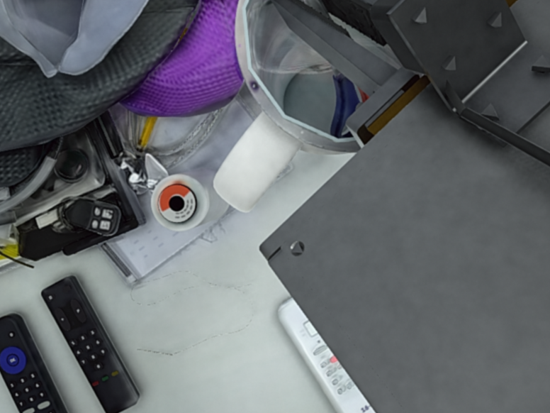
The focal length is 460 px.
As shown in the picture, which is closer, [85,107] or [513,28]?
[513,28]

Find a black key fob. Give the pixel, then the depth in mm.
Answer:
(76,212), 410 mm

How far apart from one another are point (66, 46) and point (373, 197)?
29.3cm

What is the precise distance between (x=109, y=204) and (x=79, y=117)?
0.092 metres

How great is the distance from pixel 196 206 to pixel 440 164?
0.238 meters

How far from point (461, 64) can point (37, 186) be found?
336 millimetres

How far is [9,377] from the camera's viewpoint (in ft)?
1.503

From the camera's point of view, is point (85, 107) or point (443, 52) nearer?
point (443, 52)

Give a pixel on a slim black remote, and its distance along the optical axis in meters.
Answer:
(105,362), 0.454 meters

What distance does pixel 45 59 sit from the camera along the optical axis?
0.964 feet

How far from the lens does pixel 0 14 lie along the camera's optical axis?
0.804ft

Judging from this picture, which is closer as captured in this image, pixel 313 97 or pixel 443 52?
pixel 443 52

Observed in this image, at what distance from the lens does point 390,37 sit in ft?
0.417

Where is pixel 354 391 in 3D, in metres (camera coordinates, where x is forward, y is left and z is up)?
(0.446, -0.075, -0.174)

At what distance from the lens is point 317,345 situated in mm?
444

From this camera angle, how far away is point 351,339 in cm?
12.0

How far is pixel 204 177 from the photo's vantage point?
373 mm

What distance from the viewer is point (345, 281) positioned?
127 mm

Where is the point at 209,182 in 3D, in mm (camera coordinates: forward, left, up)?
(370, 53, 19)
